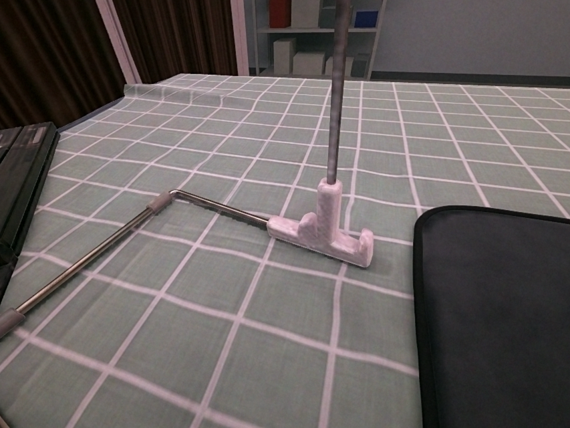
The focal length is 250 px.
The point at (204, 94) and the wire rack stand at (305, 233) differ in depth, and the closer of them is the wire rack stand at (305, 233).
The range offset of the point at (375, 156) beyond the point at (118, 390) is 14.6 centimeters.
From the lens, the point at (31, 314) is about 12.4 centimeters away.
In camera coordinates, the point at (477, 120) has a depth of 31.1 centimeters.
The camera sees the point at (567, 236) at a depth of 16.4 centimeters.
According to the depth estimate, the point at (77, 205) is 19.2 centimeters from the camera.
